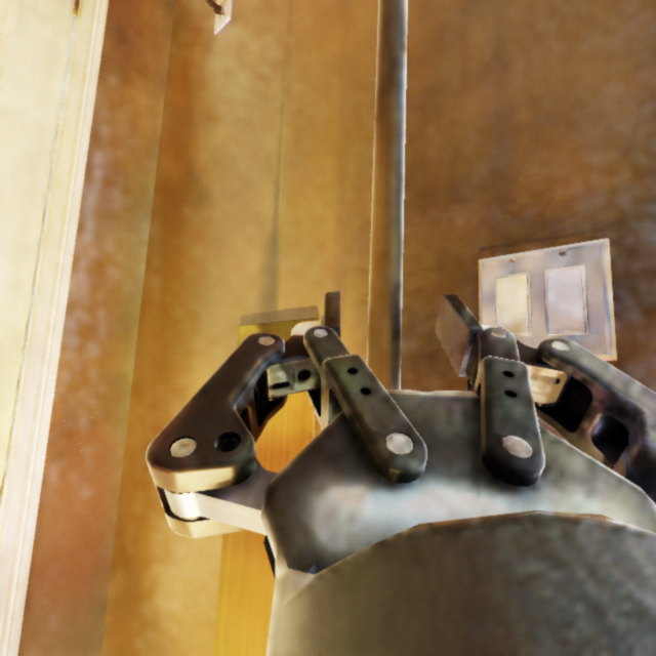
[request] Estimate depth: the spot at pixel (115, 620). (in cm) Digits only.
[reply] 85.8
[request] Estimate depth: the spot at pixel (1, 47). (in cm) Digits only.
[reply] 80.3
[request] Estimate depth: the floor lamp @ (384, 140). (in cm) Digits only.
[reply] 17.1
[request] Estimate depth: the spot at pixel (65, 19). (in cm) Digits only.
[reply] 90.0
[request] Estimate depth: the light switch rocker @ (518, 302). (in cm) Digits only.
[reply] 36.2
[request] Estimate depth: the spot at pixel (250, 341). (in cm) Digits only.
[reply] 11.8
